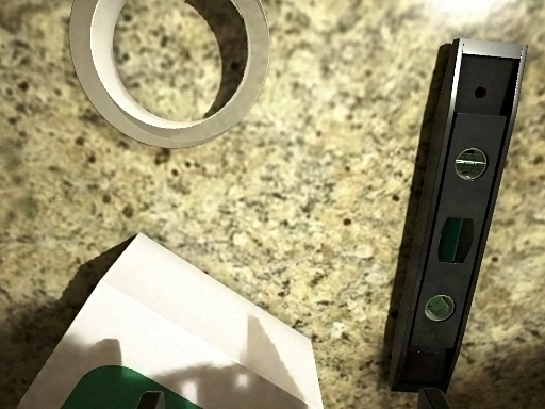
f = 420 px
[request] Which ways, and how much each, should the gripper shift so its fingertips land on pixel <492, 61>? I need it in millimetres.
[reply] About 114 mm right, 119 mm up and 113 mm forward.
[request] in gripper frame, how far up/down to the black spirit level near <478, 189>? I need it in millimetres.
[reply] The TCP, moving up or down in the gripper's frame to center on the black spirit level near <478, 189>, needs to go 49 mm up.
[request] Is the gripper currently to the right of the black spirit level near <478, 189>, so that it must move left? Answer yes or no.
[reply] No
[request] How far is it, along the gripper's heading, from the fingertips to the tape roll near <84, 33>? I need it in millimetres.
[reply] 88 mm in the pointing direction.
